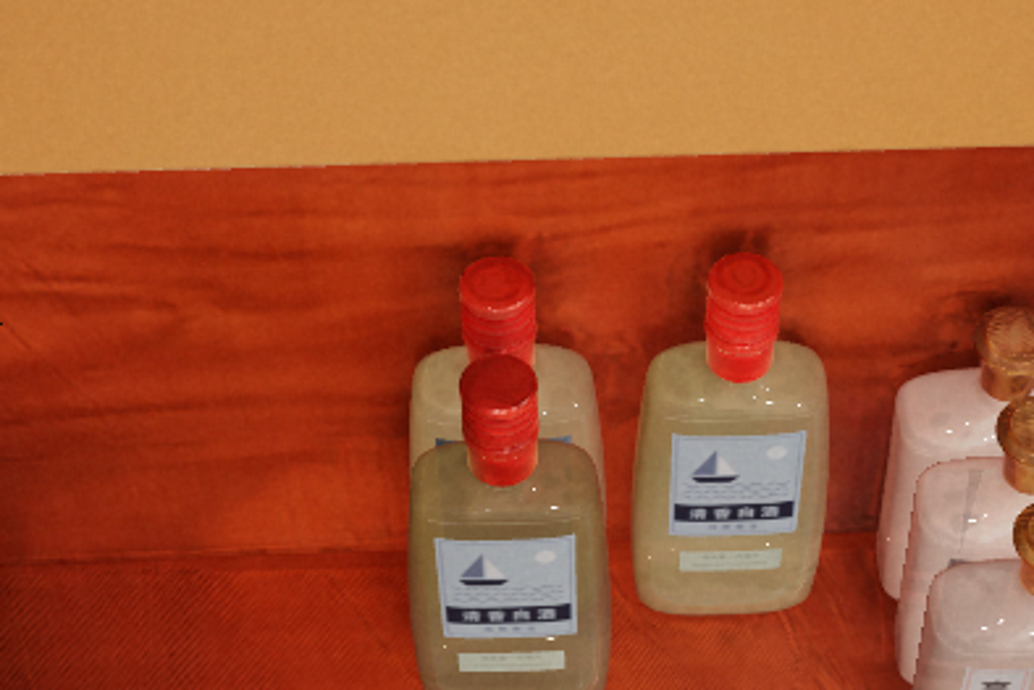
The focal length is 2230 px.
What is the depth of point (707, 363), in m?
0.684
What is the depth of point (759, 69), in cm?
26.6
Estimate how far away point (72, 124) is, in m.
0.266
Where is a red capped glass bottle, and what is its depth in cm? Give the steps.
Location: (476, 575)
Edges: (407, 575), (608, 575)
Apparent size = 608 - 407 = 201 px
Real size ≈ 6.2 cm
Depth = focal length · real size / apparent size = 2230 · 6.2 / 201 = 68.8 cm
